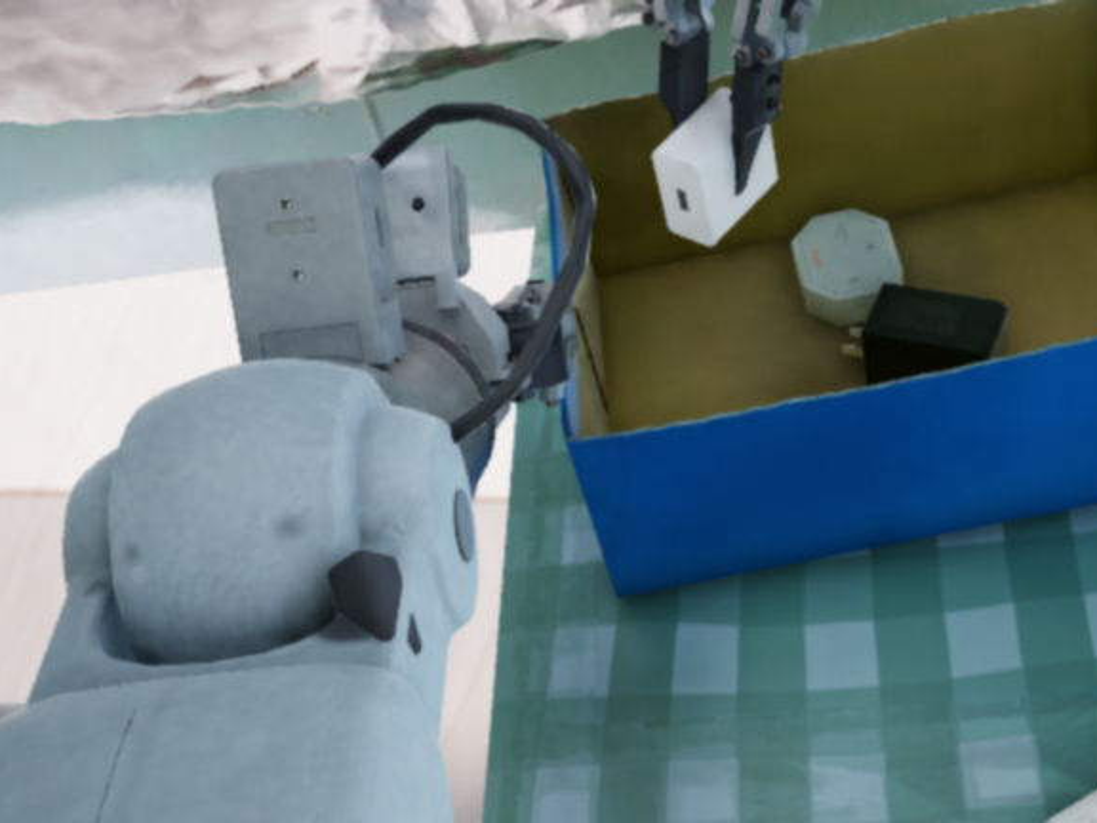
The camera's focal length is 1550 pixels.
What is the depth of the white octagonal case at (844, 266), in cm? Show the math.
Actual size ≈ 5.4 cm
Opposite edges: (798, 279), (896, 253)
Size in the image = √((896 - 798)² + (279 - 253)²) = 101 px
Depth = focal length · actual size / size in the image = 1550 · 5.4 / 101 = 82.9 cm
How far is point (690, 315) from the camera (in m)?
0.854
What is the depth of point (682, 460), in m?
0.666
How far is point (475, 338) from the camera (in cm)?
53.3
